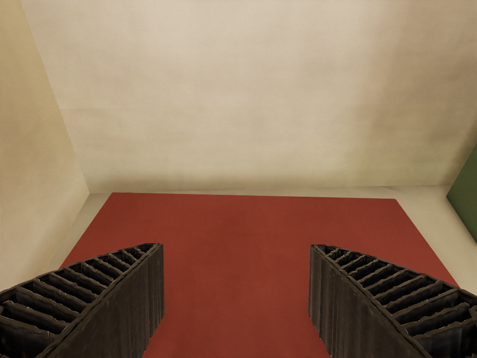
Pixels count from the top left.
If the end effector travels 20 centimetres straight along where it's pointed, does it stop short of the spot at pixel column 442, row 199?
no
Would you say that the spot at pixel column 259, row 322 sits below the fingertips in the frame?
Yes.
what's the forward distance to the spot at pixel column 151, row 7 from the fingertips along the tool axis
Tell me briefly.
10.1 centimetres or so.
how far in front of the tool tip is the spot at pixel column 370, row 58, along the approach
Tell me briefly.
12.4 centimetres.
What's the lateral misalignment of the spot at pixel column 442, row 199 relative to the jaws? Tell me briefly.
Around 20.5 centimetres to the right.
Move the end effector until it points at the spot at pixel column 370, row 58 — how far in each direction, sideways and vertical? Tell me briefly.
About 10.5 centimetres to the right and 12.0 centimetres up.
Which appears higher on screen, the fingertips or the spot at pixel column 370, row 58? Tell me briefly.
The spot at pixel column 370, row 58 is higher in the image.
